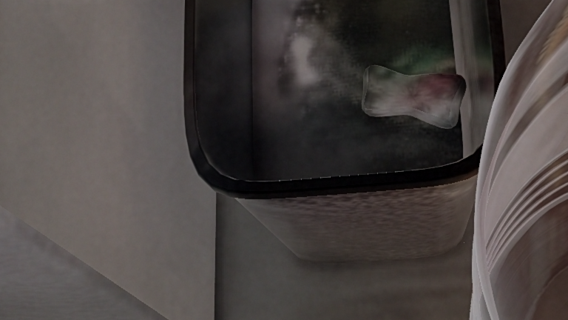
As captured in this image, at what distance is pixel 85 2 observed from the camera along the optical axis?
0.463 m

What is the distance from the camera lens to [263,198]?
0.489 meters

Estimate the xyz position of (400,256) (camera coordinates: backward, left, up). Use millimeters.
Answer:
(-669, -84, -69)

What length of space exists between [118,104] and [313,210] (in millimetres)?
124

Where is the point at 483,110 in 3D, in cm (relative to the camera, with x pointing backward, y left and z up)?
(-53.3, -11.4, 2.8)

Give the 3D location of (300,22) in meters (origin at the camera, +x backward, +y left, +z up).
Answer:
(-0.656, -0.012, 0.096)

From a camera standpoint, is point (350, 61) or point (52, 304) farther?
point (350, 61)

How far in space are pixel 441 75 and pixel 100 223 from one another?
0.826 ft

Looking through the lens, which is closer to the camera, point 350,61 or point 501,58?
point 501,58

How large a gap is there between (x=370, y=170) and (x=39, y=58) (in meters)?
0.267

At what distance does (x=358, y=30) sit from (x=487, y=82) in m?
0.158

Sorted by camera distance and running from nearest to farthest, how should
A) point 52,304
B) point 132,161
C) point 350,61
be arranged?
point 52,304
point 132,161
point 350,61

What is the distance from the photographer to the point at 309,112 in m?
0.630

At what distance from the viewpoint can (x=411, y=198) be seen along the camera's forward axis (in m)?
0.513

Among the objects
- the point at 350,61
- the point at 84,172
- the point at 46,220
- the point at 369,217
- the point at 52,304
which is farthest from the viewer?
the point at 350,61

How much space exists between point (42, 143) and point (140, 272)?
0.460 ft

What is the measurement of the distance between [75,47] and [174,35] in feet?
0.608

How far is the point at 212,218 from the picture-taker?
69.5cm

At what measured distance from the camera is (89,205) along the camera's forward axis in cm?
44.9

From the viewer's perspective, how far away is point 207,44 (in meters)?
0.543

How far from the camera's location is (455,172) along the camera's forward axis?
1.528 feet

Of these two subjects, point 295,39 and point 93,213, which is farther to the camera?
point 295,39

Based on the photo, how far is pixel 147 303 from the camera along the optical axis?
0.527 metres
